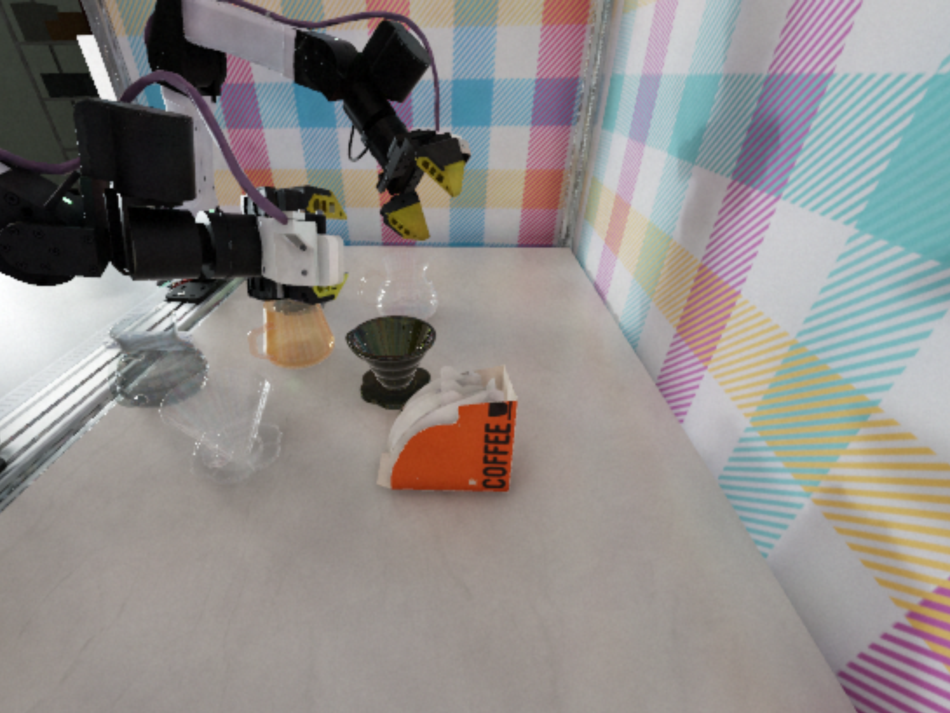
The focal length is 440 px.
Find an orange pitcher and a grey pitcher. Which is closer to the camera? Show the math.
Orange pitcher: at (307, 337), depth: about 59.9 cm
Grey pitcher: at (169, 356), depth: about 54.3 cm
Depths: 54.3 < 59.9
Answer: grey pitcher
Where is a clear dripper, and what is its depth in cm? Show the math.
Location: (243, 394)
Opposite edges: (202, 371), (253, 472)
Apparent size = sqrt((253 - 202)^2 + (472 - 371)^2) = 113 px
True size: about 12.3 cm
Depth = focal length * true size / apparent size = 440 * 12.3 / 113 = 47.9 cm
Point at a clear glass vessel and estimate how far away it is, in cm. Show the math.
Location: (405, 279)
Opposite edges: (359, 285), (434, 285)
Apparent size = 434 - 359 = 75 px
True size: about 12.4 cm
Depth = focal length * true size / apparent size = 440 * 12.4 / 75 = 72.7 cm
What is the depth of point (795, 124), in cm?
35.7
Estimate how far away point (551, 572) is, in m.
0.364
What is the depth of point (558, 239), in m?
1.089
